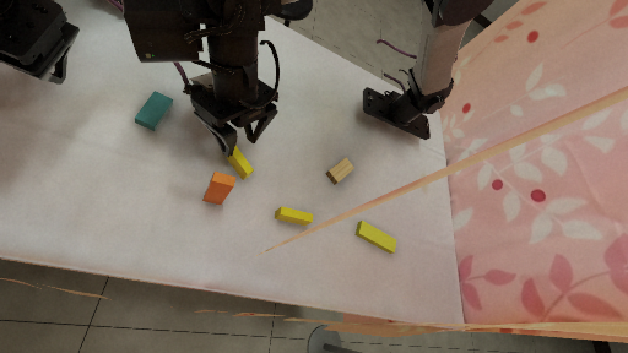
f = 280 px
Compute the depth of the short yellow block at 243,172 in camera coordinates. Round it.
45 cm
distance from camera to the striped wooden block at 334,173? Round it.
55 cm
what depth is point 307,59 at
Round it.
66 cm
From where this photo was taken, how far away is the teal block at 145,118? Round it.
42 cm
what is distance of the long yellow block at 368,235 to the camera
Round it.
53 cm
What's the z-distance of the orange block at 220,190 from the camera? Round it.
38 cm
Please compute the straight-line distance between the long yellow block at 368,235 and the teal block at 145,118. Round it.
43 cm
